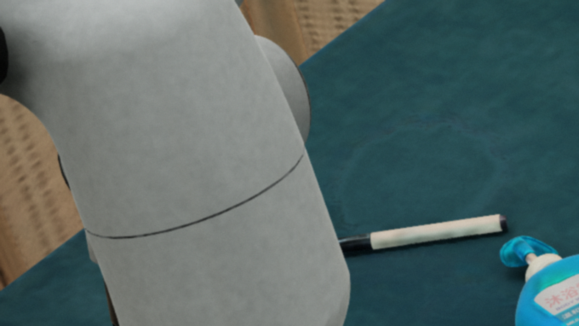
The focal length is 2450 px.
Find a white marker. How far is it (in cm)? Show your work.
Position in the image: (438, 228)
Edges: (370, 241), (507, 221)
Span in pixels = sqrt((507 - 370)**2 + (241 - 221)**2) = 138 px
Physical span ~ 11.5 cm
Depth = focal length * physical span / span in pixels = 2450 * 11.5 / 138 = 204.2 cm
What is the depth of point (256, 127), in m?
1.107
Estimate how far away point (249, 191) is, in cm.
110.6
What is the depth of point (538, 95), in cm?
217.2
